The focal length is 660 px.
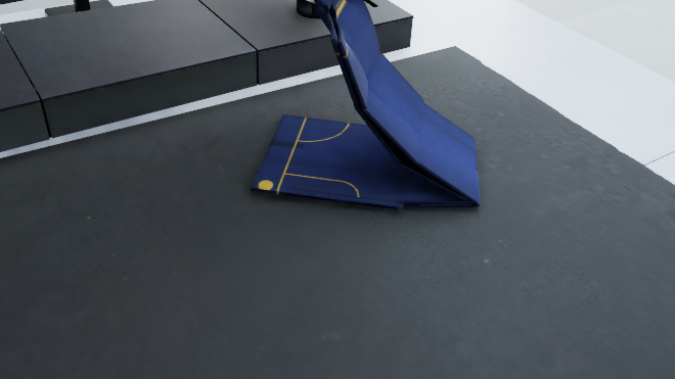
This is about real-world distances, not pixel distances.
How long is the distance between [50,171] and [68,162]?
21 mm

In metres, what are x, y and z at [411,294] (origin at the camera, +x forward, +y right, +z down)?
(0.610, 0.069, 0.098)

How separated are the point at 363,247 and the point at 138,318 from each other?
218 mm

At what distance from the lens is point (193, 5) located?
3.282 feet

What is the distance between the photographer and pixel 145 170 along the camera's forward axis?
2.439ft

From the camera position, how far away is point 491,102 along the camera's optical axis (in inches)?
35.27

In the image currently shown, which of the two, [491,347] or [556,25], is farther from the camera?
[556,25]

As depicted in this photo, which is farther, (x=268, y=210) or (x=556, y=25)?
(x=556, y=25)

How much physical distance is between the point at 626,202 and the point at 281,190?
0.389 m

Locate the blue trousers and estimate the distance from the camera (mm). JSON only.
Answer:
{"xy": [330, 162], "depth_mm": 752}

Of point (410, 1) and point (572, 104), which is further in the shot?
point (410, 1)

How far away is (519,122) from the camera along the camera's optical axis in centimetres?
85.9

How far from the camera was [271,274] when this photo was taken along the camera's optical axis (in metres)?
0.624

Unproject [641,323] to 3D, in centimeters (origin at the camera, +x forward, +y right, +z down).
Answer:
(59.1, 27.9, 12.3)

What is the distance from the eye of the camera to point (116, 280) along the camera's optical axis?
0.611 meters

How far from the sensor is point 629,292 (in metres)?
0.621

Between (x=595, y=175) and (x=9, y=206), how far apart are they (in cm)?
64.6

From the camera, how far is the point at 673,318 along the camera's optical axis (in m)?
0.597
